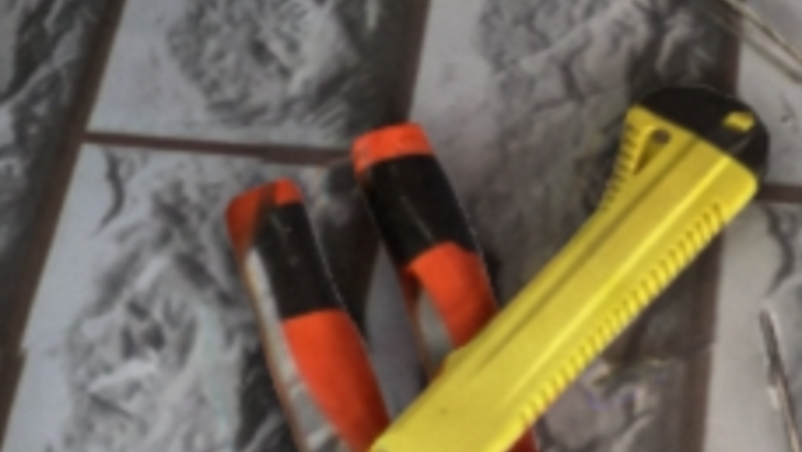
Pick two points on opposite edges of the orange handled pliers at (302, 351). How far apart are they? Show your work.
True size: about 2.5 cm
Edges: (266, 364), (356, 332)
Apparent size = sqrt((356 - 266)^2 + (364 - 332)^2) = 96 px
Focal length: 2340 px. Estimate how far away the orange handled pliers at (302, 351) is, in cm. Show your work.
Distance from the camera = focal length * true size / apparent size = 2340 * 2.5 / 96 = 60.9 cm
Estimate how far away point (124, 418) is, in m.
0.618
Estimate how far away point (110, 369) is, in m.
0.627
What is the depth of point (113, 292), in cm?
64.1
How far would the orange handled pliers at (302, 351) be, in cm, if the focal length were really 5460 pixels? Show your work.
Distance from the camera = focal length * true size / apparent size = 5460 * 2.5 / 96 = 142.2 cm
